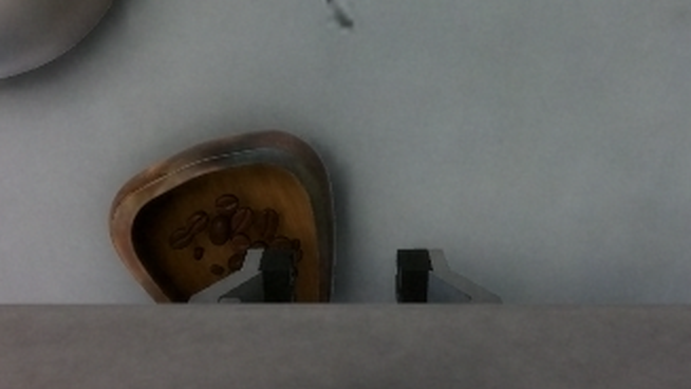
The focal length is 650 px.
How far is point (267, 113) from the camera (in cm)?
23.5
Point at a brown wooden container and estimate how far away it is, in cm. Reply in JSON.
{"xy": [284, 187], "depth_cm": 23.8}
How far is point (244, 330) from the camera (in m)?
0.145
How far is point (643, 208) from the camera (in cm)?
26.2
